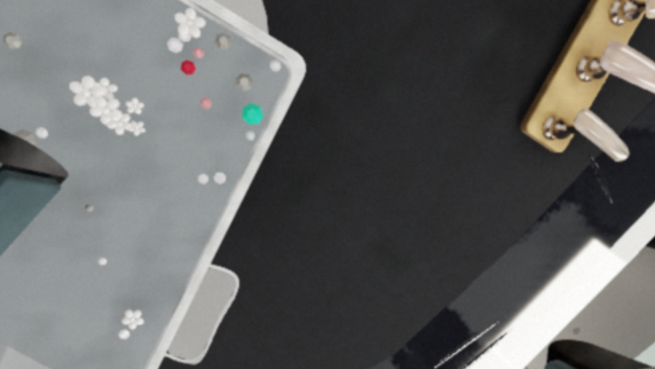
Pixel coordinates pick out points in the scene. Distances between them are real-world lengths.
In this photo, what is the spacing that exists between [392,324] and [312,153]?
0.078m

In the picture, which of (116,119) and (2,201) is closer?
(2,201)

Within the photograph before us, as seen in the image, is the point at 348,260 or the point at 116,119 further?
the point at 348,260

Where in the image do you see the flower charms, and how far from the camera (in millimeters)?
(98, 92), 131 millimeters

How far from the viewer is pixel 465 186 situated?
0.167m

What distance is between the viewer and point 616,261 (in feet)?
0.625

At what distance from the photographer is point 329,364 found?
16.9cm

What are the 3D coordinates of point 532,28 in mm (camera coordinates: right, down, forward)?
(77, -57, 161)

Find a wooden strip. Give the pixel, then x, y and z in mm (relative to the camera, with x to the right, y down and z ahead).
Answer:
[571,75], at (94, -41, 163)

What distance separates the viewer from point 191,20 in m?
0.133

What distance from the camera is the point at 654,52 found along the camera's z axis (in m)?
0.173

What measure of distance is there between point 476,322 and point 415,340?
0.029 m

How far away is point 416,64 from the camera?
0.155 meters

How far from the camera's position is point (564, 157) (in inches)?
6.84

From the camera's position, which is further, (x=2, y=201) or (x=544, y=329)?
(x=544, y=329)

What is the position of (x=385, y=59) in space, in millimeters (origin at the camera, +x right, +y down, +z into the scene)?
(21, -43, 152)

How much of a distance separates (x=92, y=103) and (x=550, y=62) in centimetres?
15.8

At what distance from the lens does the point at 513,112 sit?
0.166 metres

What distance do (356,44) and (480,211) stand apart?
0.081m
